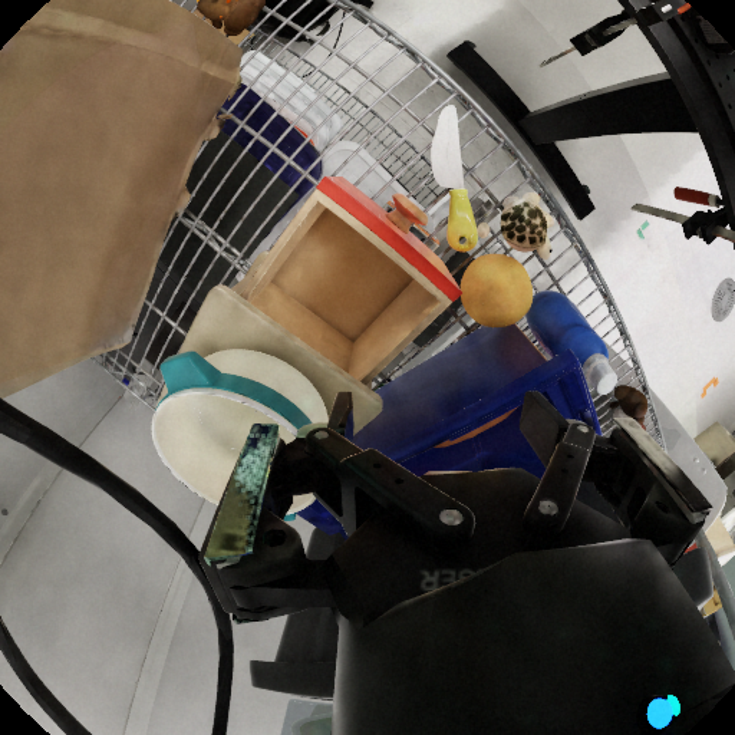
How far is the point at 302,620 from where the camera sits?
359 mm

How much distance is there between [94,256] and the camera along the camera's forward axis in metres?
0.212

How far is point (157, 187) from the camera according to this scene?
0.741 ft

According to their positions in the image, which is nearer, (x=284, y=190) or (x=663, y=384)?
(x=284, y=190)

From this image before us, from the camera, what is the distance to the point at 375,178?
608 mm

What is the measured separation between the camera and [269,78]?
0.476 meters

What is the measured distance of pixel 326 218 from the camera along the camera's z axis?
269 millimetres

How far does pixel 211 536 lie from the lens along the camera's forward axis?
6.2 cm

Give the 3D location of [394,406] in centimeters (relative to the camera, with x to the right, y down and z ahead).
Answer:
(2.5, 3.7, 30.9)

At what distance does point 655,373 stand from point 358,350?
1.601 metres

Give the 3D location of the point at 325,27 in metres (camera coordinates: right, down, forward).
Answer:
(-0.122, -0.976, 0.601)

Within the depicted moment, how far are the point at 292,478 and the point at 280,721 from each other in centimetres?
100.0

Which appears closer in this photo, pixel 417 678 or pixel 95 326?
pixel 417 678

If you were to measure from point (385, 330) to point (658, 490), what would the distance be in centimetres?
22.6

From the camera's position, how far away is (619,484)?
10.5 centimetres

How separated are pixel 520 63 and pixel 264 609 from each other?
121.0cm

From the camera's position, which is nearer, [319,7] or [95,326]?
[95,326]
